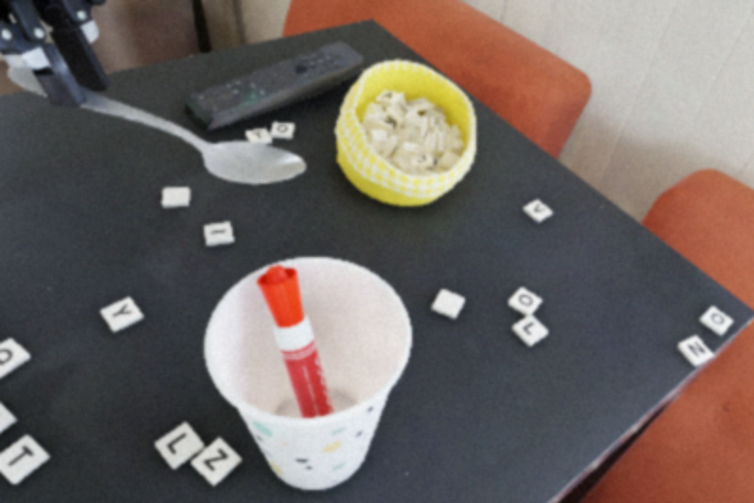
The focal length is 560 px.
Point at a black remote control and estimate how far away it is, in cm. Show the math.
Location: (284, 87)
Endpoints: (189, 117), (362, 55)
Apparent span = sqrt((362 - 189)^2 + (117 - 55)^2) = 184 px
Actual span: about 18.1 cm
Depth = focal length * actual span / apparent span = 560 * 18.1 / 184 = 55.1 cm
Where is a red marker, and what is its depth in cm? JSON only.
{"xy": [299, 354], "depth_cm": 26.9}
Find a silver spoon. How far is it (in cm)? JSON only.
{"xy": [240, 163], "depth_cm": 35.9}
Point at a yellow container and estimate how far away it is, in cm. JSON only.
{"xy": [405, 186], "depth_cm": 44.5}
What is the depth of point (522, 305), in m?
0.414
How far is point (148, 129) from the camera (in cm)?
49.5
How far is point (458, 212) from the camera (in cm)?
48.0
